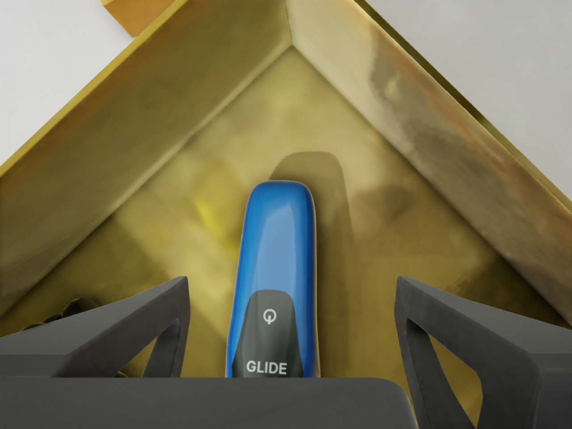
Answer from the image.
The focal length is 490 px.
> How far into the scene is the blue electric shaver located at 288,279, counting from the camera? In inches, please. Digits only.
9.9
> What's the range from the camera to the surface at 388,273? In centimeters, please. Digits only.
28.2
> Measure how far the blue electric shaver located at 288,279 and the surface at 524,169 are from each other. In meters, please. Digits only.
0.124
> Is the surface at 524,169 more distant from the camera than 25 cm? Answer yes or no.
No
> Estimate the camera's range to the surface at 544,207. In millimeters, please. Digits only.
183
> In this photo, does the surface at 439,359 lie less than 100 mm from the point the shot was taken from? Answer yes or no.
No
